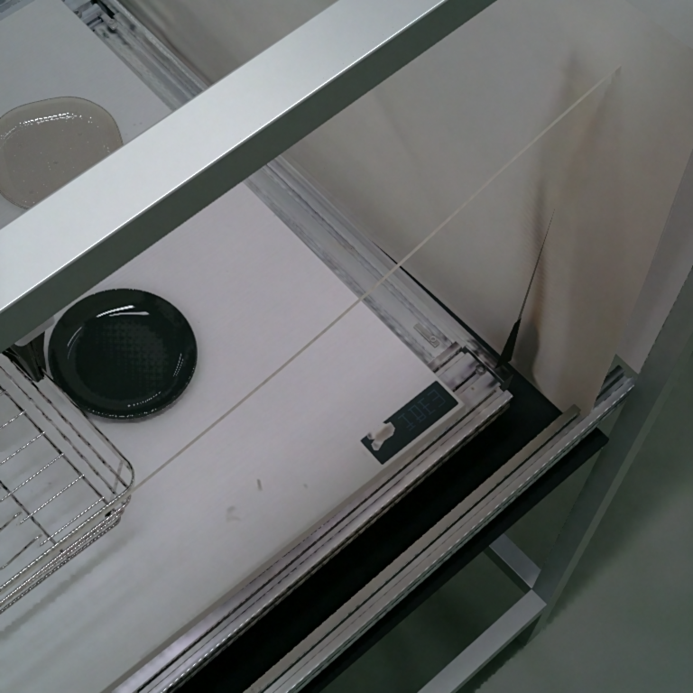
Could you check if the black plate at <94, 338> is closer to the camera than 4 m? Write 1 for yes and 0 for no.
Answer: 1
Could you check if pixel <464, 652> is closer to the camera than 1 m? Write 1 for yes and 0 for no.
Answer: 0
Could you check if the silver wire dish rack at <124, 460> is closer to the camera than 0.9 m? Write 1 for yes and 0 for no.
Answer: 0
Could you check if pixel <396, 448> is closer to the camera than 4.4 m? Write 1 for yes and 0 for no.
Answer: 1
